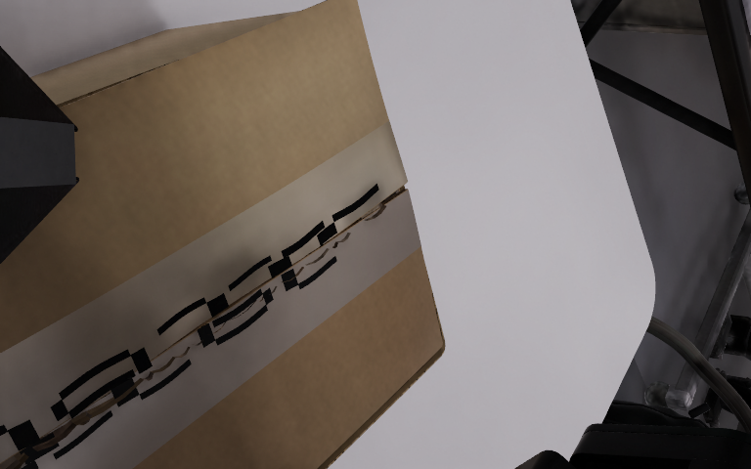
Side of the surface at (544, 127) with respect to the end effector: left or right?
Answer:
Right
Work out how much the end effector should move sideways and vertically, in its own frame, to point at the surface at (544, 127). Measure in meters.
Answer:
0.148 meters to the right, 0.023 meters up
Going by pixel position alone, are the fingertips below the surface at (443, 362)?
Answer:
No
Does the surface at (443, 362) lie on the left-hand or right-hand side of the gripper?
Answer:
Right
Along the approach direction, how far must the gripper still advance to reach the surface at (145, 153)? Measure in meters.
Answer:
0.050 meters
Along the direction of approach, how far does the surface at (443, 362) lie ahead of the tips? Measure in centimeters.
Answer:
33.0 centimeters
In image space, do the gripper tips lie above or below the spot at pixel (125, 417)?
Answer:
Above
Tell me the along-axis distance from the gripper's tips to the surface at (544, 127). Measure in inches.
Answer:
16.6 inches
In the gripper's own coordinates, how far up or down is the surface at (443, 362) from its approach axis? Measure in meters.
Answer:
0.124 meters down
